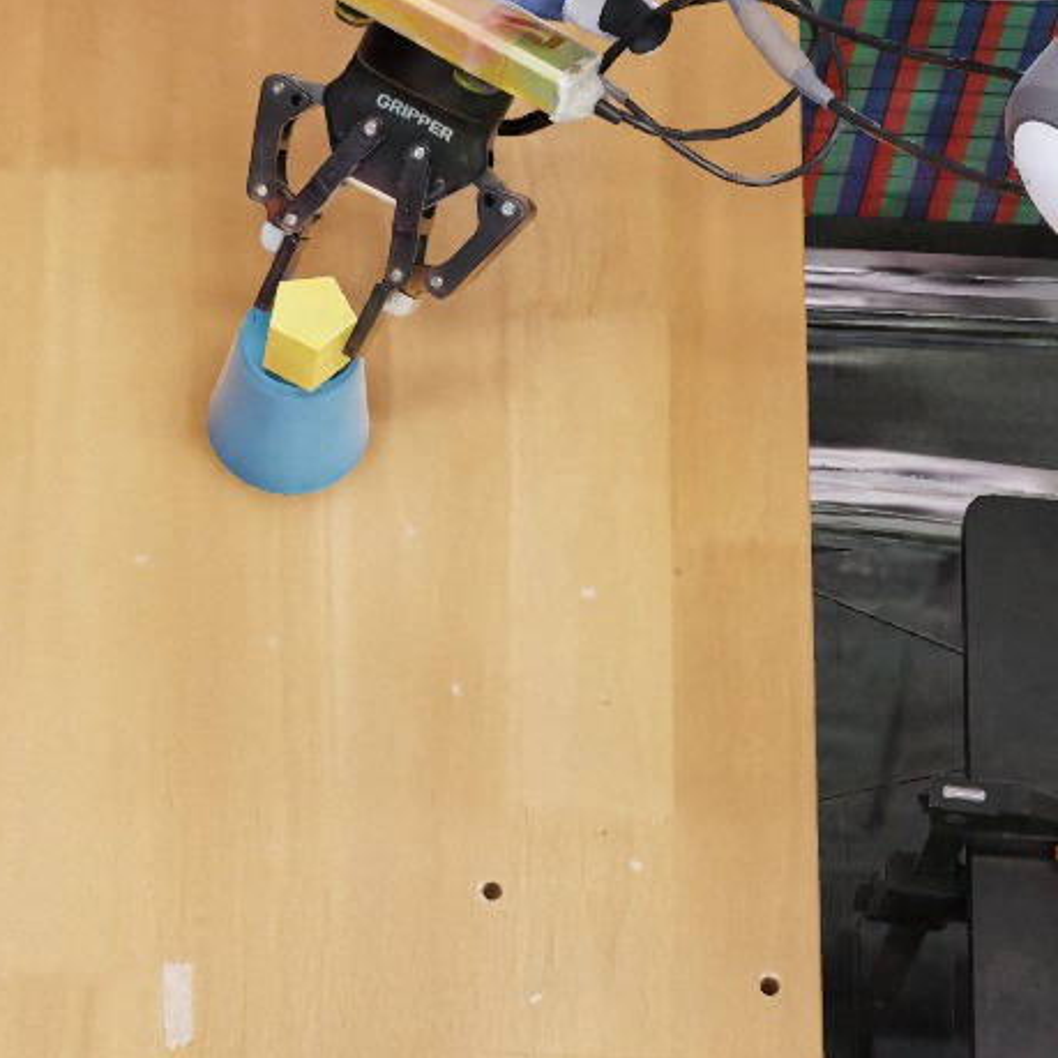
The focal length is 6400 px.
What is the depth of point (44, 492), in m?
3.029
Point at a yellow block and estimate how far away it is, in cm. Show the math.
Position in the image: (300, 310)
Endpoints: (301, 386), (321, 276)
Size in the image = sqrt((321 - 301)^2 + (386 - 276)^2) = 112 px
Actual size ≈ 5.3 cm
Depth = focal length * actual size / size in the image = 6400 * 5.3 / 112 = 302.9 cm
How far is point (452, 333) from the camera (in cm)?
308.7
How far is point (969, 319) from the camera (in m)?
3.901
